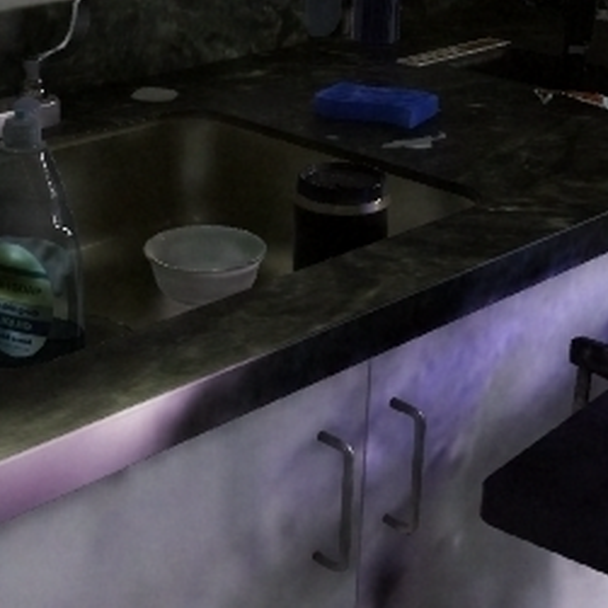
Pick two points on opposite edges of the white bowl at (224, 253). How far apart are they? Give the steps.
Physical span: about 11.5 cm
Edges: (155, 278), (261, 239)
Span in pixels = sqrt((261 - 155)^2 + (278 - 239)^2) = 113 px
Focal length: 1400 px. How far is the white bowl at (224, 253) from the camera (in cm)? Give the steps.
Depth = focal length * physical span / span in pixels = 1400 * 11.5 / 113 = 142.5 cm
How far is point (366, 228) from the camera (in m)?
1.193
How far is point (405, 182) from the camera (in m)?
1.299
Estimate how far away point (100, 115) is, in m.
1.440
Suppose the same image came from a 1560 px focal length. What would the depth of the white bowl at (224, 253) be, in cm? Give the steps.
Depth = focal length * physical span / span in pixels = 1560 * 11.5 / 113 = 158.8 cm
